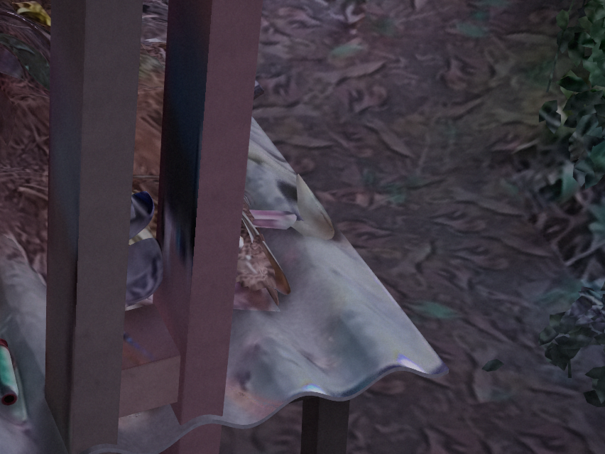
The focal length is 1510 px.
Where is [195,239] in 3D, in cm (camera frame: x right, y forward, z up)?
(-6.5, 91.8, -0.7)

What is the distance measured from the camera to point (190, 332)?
3.170ft

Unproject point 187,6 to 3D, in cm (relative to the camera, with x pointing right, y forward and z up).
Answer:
(-6.5, 85.4, 12.5)

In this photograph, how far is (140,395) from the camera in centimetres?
99.5

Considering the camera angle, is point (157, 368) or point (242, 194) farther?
point (157, 368)

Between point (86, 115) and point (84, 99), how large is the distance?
11mm

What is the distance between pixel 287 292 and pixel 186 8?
1.097ft

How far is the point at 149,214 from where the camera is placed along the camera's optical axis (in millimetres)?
954

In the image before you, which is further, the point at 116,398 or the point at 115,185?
the point at 116,398

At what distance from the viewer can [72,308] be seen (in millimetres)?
916

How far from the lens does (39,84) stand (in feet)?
4.163

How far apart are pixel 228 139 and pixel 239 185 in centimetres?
3.7

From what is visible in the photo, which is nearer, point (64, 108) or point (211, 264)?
point (64, 108)

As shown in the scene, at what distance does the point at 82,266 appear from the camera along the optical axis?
88.9 centimetres

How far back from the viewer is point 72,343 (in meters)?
0.931

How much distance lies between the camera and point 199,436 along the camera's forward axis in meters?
1.033

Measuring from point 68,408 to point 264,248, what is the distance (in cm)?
23.9
